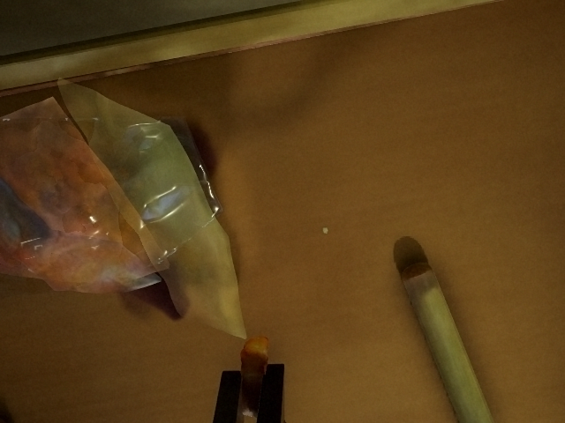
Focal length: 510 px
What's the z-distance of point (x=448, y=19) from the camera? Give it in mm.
179 millimeters.
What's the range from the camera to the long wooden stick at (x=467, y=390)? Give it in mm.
Around 199 millimeters.
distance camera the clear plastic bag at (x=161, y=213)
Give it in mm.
Its depth is about 164 millimeters.
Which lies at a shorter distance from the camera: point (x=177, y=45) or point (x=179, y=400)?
It looks like point (x=177, y=45) is nearer.
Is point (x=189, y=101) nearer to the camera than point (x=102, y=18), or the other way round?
Point (x=102, y=18), it seems.
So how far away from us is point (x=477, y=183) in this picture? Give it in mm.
The camera is 192 millimeters from point (x=477, y=183).
